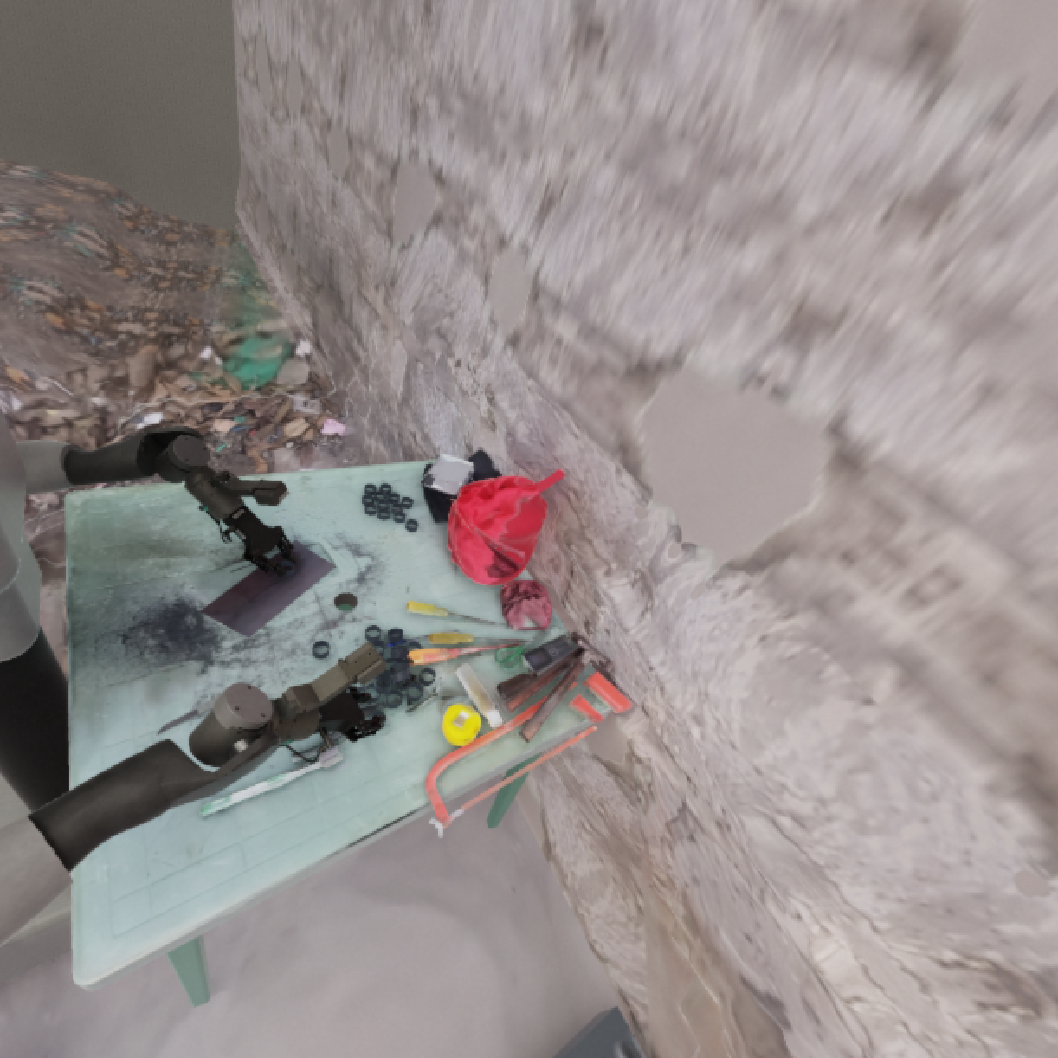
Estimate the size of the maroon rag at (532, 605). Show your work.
True span ≈ 11.8 cm
Opposite edges: (500, 605), (552, 605)
Span in the image = 552 - 500 = 52 px
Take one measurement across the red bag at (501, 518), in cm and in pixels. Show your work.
True span ≈ 18.3 cm
Opposite edges: (457, 500), (538, 534)
Span in the image = √((538 - 457)² + (534 - 500)²) = 88 px
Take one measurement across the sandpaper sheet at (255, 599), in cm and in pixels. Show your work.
True span ≈ 22.7 cm
Opposite edges: (223, 624), (317, 554)
Span in the image = √((317 - 223)² + (624 - 554)²) = 117 px
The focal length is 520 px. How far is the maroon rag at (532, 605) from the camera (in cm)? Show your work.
Distance = focal length × true span / span in the image = 520 × 11.8 / 52 = 118.0 cm
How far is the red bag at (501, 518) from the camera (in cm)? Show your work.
Distance = focal length × true span / span in the image = 520 × 18.3 / 88 = 108.1 cm
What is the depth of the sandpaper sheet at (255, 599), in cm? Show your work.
Distance = focal length × true span / span in the image = 520 × 22.7 / 117 = 100.9 cm
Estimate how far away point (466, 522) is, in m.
1.071
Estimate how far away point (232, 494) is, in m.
0.922
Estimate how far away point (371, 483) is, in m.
1.302
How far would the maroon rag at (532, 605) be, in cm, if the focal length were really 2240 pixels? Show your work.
Distance = focal length × true span / span in the image = 2240 × 11.8 / 52 = 508.3 cm
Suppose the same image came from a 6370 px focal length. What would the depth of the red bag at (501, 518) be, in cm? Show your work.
Distance = focal length × true span / span in the image = 6370 × 18.3 / 88 = 1324.7 cm
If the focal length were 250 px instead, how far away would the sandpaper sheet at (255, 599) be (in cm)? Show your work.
Distance = focal length × true span / span in the image = 250 × 22.7 / 117 = 48.5 cm
